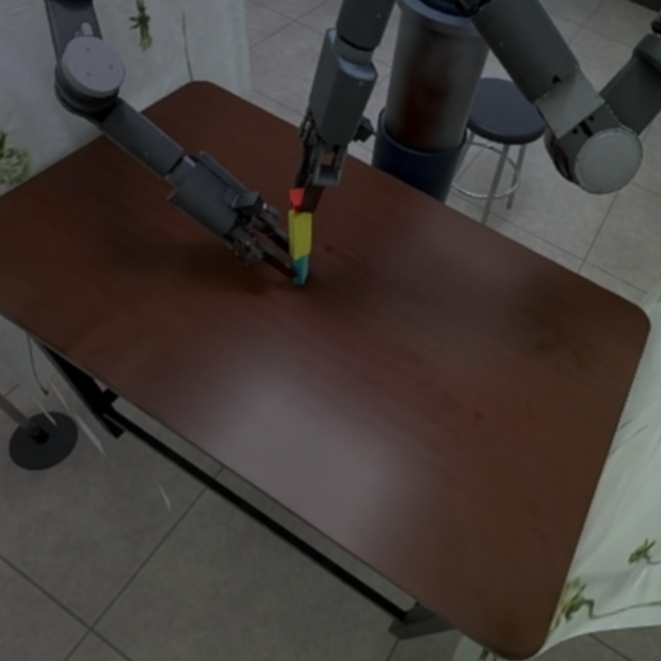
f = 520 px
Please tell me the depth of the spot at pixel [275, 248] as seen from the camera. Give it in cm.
The depth is 85.8 centimetres.
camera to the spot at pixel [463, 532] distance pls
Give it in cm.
Its depth is about 63.2 centimetres.
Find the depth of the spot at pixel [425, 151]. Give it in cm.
The depth is 95.1 centimetres.
